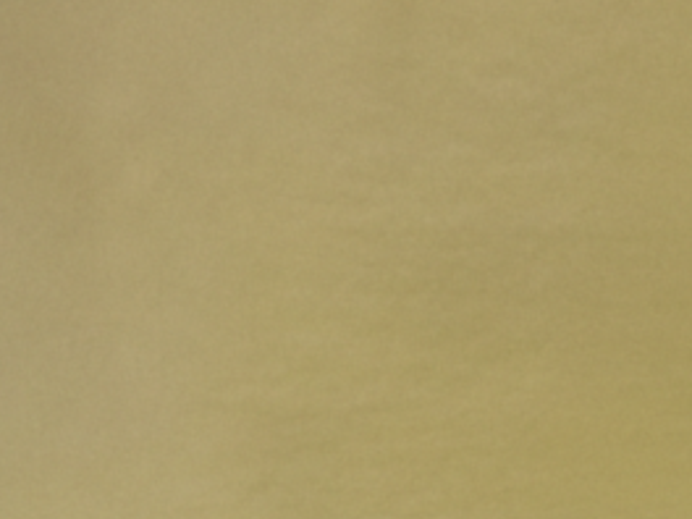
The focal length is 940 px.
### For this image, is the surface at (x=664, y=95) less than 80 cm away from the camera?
yes

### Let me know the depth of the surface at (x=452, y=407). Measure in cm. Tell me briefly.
The surface at (x=452, y=407) is at a depth of 31.3 cm.

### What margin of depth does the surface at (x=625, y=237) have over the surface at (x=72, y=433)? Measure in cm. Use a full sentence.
Compared with the surface at (x=72, y=433), the surface at (x=625, y=237) is farther from the lens by 8.6 cm.

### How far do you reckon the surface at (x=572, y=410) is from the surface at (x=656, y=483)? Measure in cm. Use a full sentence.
The 3D distance between the surface at (x=572, y=410) and the surface at (x=656, y=483) comes to 6.6 cm.

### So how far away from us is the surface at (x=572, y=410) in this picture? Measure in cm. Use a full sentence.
In camera coordinates, the surface at (x=572, y=410) has a depth of 34.2 cm.

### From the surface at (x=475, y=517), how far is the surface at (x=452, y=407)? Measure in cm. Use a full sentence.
From the surface at (x=475, y=517) to the surface at (x=452, y=407) it is 4.9 cm.

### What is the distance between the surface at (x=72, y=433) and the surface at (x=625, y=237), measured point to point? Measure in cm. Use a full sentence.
The 3D distance between the surface at (x=72, y=433) and the surface at (x=625, y=237) comes to 19.8 cm.

